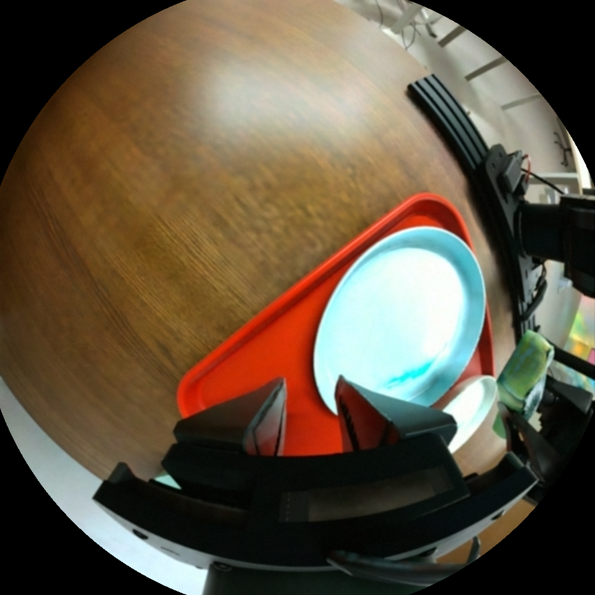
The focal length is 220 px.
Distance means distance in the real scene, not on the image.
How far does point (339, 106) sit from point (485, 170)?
0.485 ft

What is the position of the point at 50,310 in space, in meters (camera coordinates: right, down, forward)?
(-0.253, 0.013, 0.120)

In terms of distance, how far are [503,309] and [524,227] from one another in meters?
0.131

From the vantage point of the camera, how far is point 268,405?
0.069 metres

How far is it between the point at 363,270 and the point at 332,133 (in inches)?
4.26

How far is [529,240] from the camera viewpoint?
0.429 feet

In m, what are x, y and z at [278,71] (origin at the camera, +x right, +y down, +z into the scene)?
(-0.016, -0.182, 0.109)

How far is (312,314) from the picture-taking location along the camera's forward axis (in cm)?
16.0

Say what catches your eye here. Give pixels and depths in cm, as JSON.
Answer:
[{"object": "plate", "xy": [415, 300], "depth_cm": 16.8}]

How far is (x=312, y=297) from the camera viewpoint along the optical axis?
15.7cm

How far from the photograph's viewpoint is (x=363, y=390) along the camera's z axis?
0.279 ft

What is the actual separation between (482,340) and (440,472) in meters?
0.265

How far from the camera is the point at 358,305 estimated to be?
16.0cm

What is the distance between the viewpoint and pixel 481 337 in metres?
0.199

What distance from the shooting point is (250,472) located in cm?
3.5

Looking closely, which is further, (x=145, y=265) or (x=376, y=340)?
(x=376, y=340)

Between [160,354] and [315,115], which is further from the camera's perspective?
[160,354]

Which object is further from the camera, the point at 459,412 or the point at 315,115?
the point at 459,412
